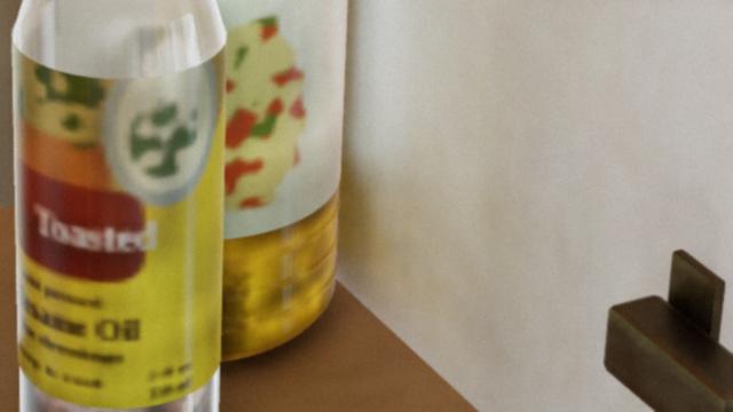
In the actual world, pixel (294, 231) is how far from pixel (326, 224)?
That's roughly 1.6 centimetres.
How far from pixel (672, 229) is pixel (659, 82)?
Around 3.5 centimetres, point to point.
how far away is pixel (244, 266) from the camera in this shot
About 77.9 centimetres.
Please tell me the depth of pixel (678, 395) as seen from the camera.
65.9 centimetres, roughly.
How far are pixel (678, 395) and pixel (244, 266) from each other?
The distance is about 16.1 centimetres.
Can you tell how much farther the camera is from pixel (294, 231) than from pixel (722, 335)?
Depth difference is 11.4 centimetres.
